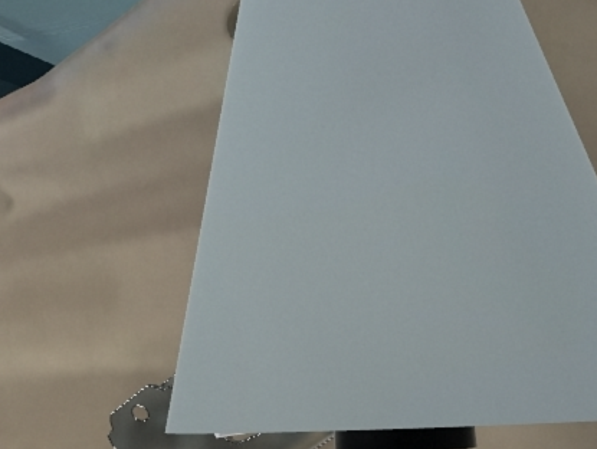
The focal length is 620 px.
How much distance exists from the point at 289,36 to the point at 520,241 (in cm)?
9.6

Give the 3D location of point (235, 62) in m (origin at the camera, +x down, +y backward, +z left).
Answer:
(-0.059, -0.221, 0.023)

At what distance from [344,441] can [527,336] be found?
0.082 metres

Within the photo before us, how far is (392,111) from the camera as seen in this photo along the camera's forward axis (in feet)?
0.553

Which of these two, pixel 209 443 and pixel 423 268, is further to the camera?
pixel 209 443

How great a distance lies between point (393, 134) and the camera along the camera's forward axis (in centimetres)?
16.5

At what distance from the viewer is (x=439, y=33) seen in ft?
0.597

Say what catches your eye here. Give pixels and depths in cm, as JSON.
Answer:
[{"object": "table lamp", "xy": [389, 292], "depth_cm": 14.6}]

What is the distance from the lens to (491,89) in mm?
175

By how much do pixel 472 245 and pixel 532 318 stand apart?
0.069ft

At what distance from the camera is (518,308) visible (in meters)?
0.143

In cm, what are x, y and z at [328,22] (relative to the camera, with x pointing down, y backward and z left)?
(-6.3, -19.0, -0.9)

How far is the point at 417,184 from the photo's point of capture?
0.157 meters

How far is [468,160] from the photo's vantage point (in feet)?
0.529

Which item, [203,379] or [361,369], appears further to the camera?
[203,379]

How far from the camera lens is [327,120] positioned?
6.82 inches

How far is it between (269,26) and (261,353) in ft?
0.364
